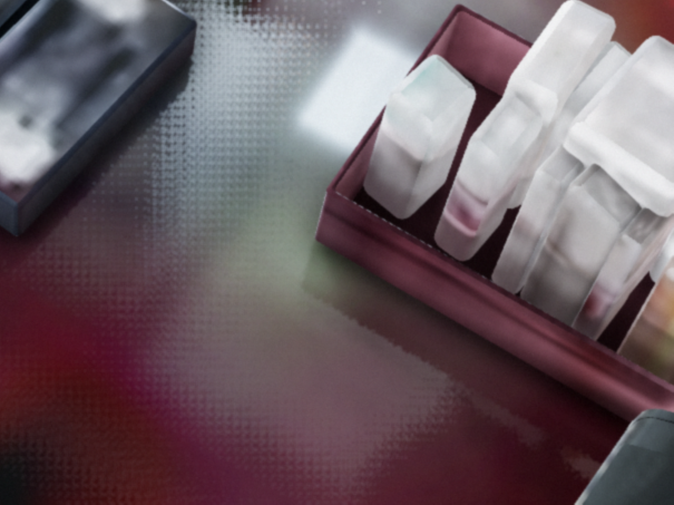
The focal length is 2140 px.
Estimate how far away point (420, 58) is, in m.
0.767
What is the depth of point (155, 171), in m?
0.775
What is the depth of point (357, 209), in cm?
73.3
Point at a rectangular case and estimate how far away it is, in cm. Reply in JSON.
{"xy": [13, 94], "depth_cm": 75.9}
